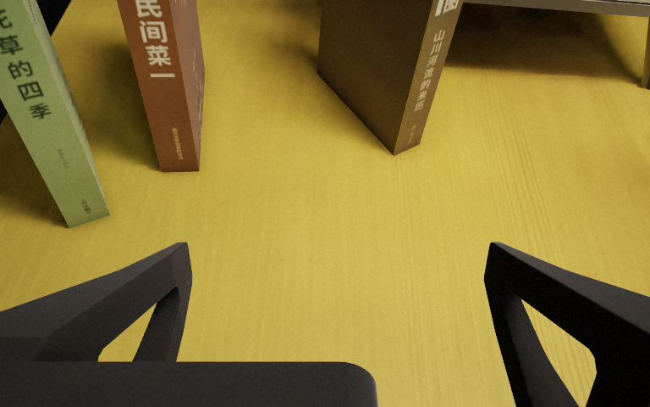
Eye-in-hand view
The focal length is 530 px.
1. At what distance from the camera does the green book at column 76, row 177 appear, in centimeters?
48.6 cm
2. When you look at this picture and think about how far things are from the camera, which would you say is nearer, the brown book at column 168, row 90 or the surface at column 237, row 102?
The brown book at column 168, row 90
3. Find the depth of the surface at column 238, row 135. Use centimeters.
62.6 cm
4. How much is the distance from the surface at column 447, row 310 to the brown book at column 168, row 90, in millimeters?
334 mm
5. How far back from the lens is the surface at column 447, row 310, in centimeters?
50.8 cm
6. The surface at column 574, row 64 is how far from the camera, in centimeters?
75.8 cm
